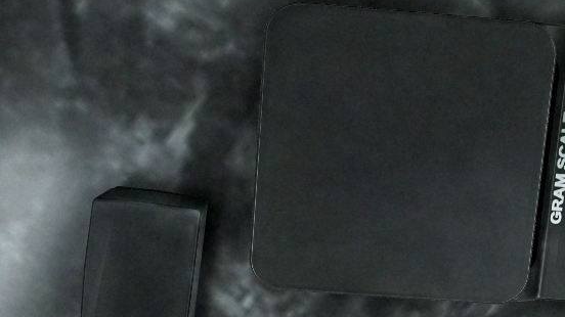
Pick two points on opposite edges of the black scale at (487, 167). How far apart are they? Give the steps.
Physical span: about 12.7 cm
Edge pixels: (449, 301), (468, 16)
Span in the image = sqrt((468 - 449)^2 + (301 - 16)^2) = 286 px
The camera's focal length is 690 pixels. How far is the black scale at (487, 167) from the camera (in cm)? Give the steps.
Depth = focal length * physical span / span in the image = 690 * 12.7 / 286 = 30.6 cm
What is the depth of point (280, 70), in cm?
29.6
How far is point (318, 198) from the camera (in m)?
0.304
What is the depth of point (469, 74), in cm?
29.9
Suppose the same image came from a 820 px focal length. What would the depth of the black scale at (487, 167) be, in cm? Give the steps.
Depth = focal length * physical span / span in the image = 820 * 12.7 / 286 = 36.4 cm
